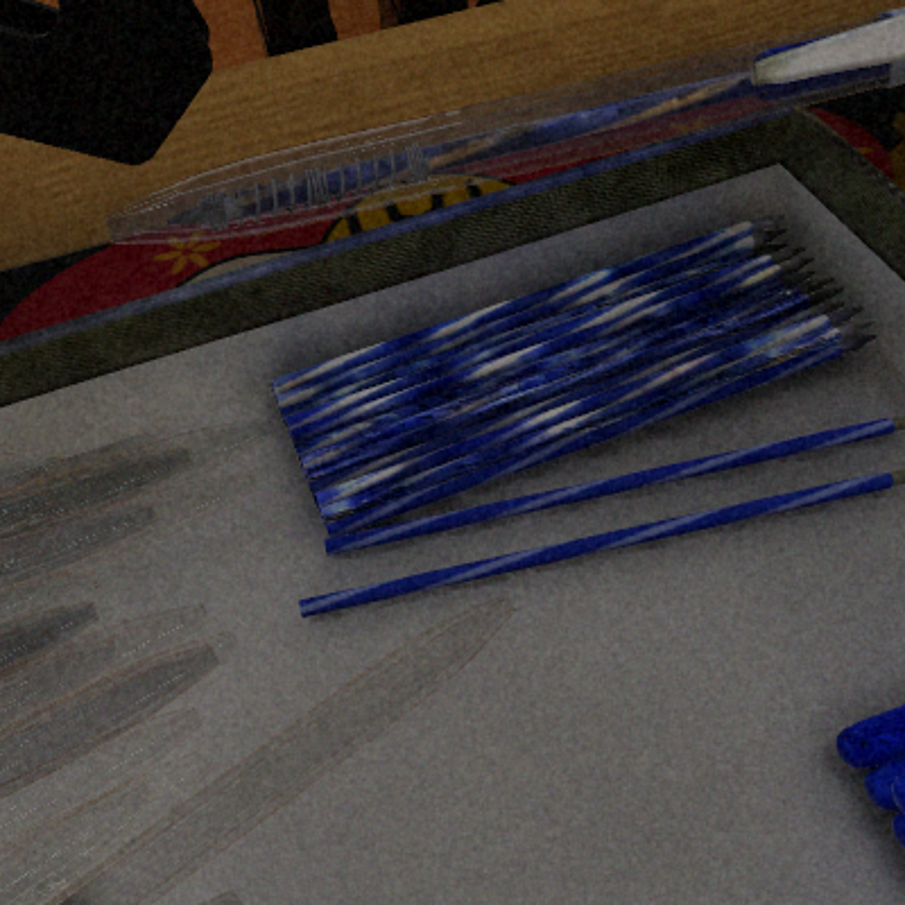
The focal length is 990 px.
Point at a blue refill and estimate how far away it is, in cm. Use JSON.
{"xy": [566, 449], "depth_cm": 18.8}
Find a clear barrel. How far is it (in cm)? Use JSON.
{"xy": [283, 781], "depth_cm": 14.9}
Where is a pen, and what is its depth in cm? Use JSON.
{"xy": [342, 186], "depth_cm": 11.7}
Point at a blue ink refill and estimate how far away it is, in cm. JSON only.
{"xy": [401, 532], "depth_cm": 18.1}
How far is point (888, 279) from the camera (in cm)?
19.1
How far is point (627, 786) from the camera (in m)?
0.152
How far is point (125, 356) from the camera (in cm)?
19.0
